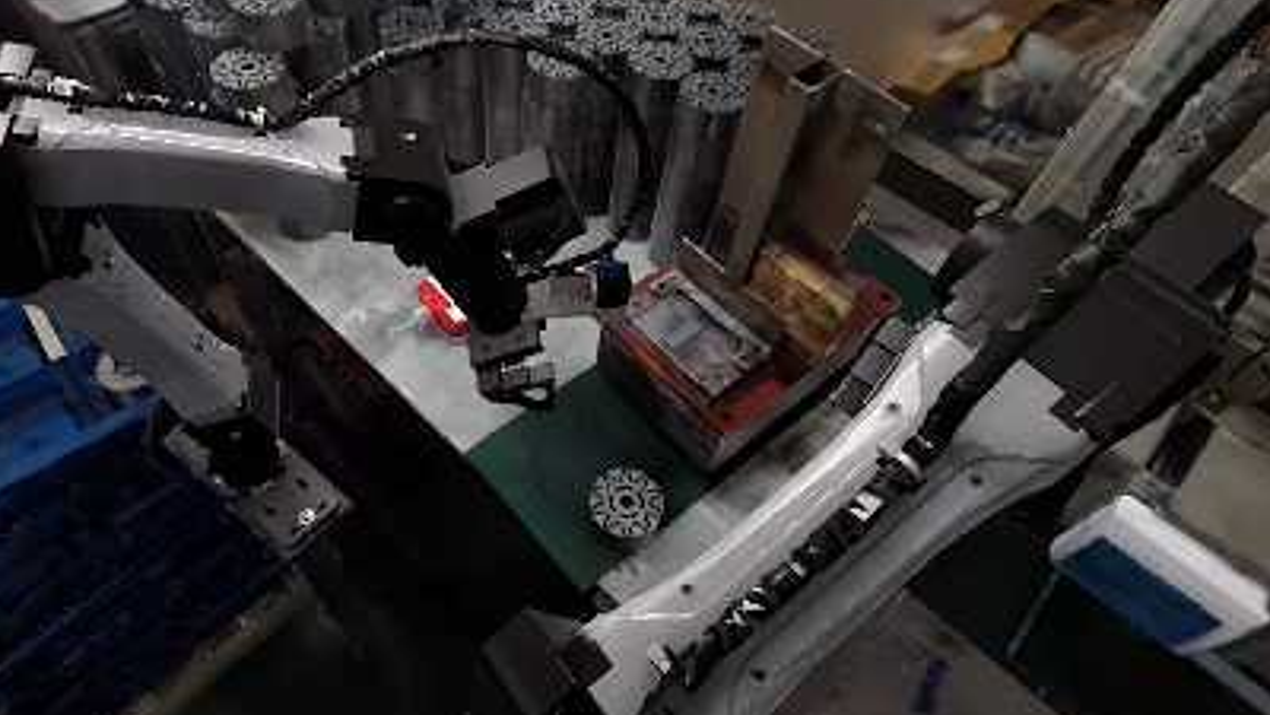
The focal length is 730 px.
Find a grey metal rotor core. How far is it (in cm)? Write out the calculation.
Location: (639, 506)
Edge pixels: (625, 470), (625, 552)
Size in pixels = 552 - 470 = 82 px
True size ≈ 8.2 cm
Distance = focal length × true size / size in pixels = 730 × 8.2 / 82 = 73.0 cm
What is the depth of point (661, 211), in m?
0.911
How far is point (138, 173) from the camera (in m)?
0.428
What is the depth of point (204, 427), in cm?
63.4
